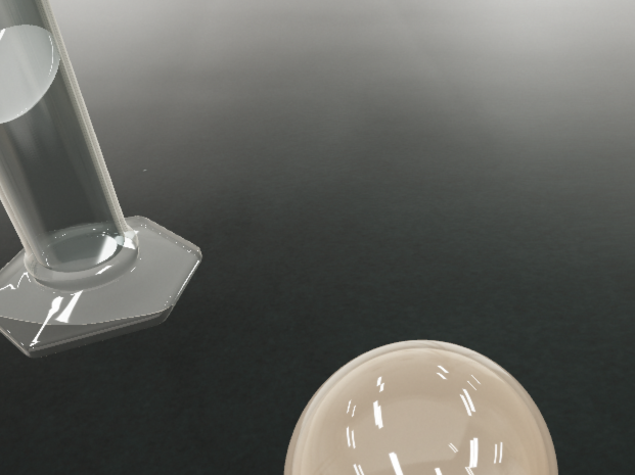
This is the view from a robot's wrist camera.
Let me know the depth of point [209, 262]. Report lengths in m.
The depth is 0.200 meters.
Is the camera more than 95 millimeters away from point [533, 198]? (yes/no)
yes
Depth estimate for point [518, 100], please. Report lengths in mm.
The depth is 309 millimeters.
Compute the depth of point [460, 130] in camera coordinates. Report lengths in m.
That's 0.280 meters.
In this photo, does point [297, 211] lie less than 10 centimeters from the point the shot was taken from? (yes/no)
no
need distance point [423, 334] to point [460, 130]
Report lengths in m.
0.149 meters
